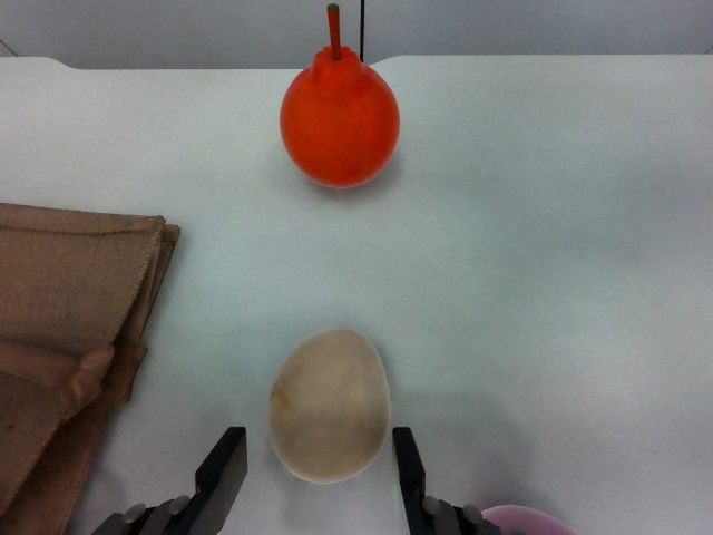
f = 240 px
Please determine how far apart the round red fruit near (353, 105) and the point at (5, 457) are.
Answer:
Best guess: 234 mm.
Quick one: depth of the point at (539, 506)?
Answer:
Roughly 117 mm.
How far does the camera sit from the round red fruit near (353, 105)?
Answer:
134 mm.
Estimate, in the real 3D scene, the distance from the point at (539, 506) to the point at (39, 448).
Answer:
That's roughly 232 mm.
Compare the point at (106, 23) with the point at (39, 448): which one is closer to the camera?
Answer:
That would be the point at (39, 448).
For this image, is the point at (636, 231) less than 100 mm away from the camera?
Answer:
no
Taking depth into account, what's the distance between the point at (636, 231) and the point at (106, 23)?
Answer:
That's roughly 527 mm.
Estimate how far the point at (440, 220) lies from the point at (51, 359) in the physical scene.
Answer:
My estimate is 237 mm.
